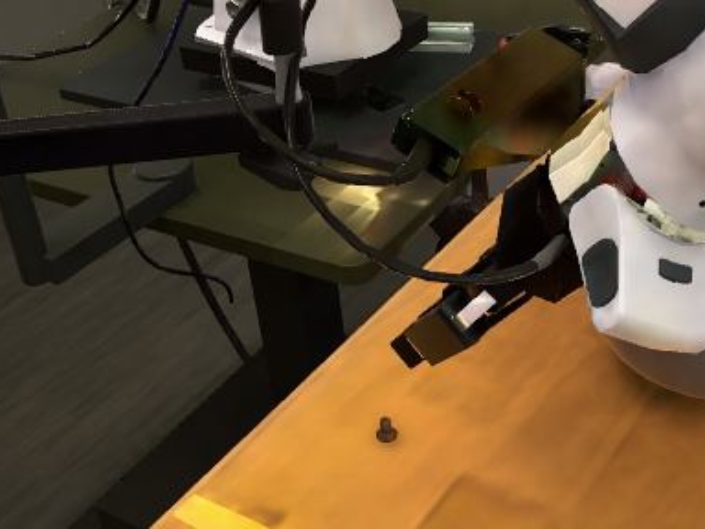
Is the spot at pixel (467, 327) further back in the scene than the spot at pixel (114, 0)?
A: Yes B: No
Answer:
B
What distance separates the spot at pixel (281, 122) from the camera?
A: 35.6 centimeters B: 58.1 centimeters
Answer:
B
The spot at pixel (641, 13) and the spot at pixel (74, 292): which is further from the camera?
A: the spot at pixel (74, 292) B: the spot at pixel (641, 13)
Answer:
A
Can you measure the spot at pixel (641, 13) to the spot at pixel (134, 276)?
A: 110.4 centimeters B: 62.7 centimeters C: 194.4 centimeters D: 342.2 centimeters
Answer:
C
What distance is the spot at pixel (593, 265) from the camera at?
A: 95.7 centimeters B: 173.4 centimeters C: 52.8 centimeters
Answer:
C
